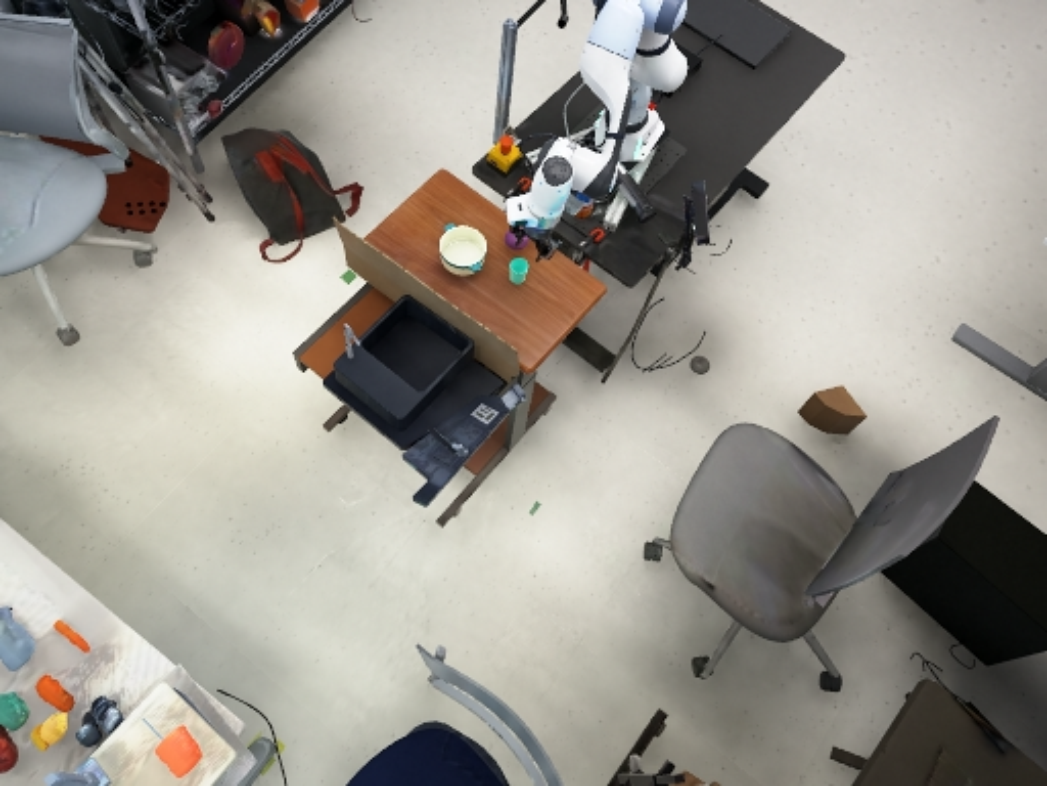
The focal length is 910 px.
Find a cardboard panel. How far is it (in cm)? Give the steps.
Pixel: (356, 248)
Edges: (341, 243), (519, 371)
Apparent size = √((519 - 341)² + (371 - 243)²) = 219 px
Actual size ≈ 60.3 cm
Depth = focal length × actual size / apparent size = 910 × 60.3 / 219 = 250.6 cm
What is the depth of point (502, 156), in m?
2.637
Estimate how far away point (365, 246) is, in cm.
233.0
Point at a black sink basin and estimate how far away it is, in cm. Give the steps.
Pixel: (412, 342)
Edges: (344, 325), (476, 451)
Apparent size = √((476 - 344)² + (451 - 325)²) = 182 px
Actual size ≈ 46.7 cm
Depth = focal length × actual size / apparent size = 910 × 46.7 / 182 = 233.5 cm
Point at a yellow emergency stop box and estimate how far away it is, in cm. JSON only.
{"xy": [502, 164], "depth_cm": 263.8}
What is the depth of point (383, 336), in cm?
246.9
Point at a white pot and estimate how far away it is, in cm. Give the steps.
Pixel: (454, 250)
Edges: (440, 245), (484, 255)
Apparent size = √((484 - 440)² + (255 - 245)²) = 45 px
Actual size ≈ 12.4 cm
Depth = focal length × actual size / apparent size = 910 × 12.4 / 45 = 250.8 cm
